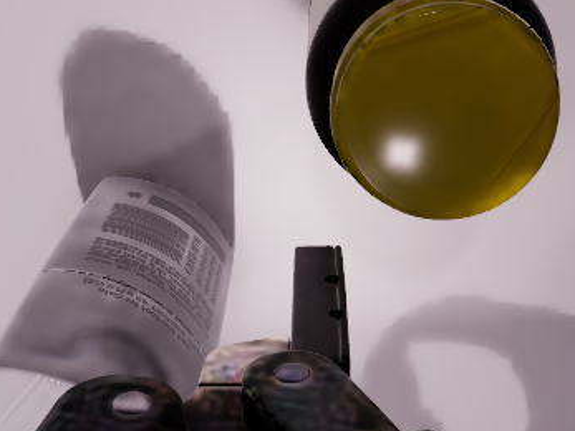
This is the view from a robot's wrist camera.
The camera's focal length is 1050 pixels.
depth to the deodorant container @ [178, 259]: 26.2 cm.
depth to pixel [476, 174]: 18.4 cm.
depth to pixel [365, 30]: 18.2 cm.
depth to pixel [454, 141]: 18.2 cm.
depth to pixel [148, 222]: 27.1 cm.
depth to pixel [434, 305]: 31.3 cm.
